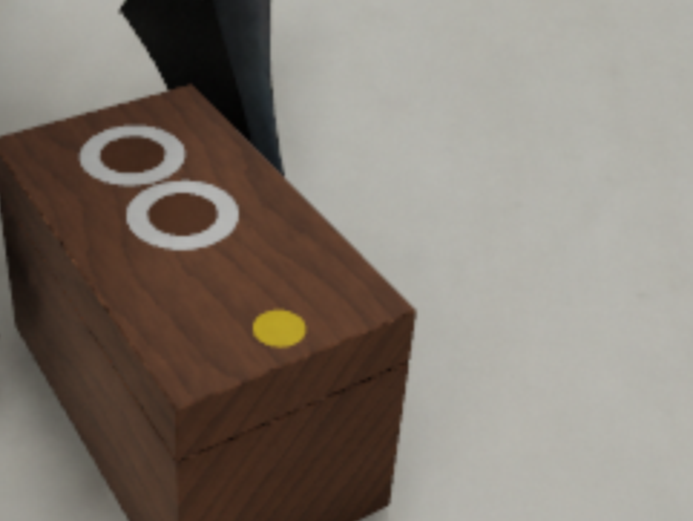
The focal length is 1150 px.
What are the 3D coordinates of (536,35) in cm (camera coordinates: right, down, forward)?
(5.8, -6.9, 35.1)

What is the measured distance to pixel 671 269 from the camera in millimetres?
269

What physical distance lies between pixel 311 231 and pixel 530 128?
134 mm

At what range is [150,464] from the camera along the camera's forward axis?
181 millimetres

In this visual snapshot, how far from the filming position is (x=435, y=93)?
322 millimetres

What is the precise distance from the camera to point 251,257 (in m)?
0.187

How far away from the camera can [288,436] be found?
0.593 feet

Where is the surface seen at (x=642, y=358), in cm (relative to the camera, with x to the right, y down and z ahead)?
(6.2, 2.0, 24.6)

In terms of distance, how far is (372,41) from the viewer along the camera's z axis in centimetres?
34.2

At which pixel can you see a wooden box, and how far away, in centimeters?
[217,318], 17.6 centimeters

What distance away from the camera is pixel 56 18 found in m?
0.340

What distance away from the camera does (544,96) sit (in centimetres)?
32.4
